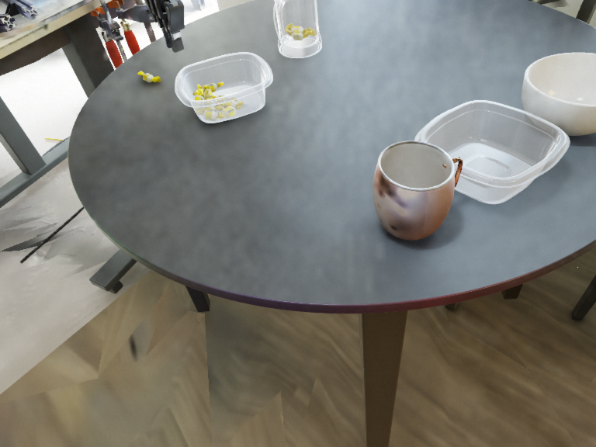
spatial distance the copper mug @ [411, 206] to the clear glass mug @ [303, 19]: 576 millimeters.
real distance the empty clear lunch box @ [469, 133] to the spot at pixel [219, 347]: 956 millimeters.
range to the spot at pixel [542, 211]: 593 millimeters.
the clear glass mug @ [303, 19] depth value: 919 millimeters.
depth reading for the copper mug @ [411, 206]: 515 millimeters.
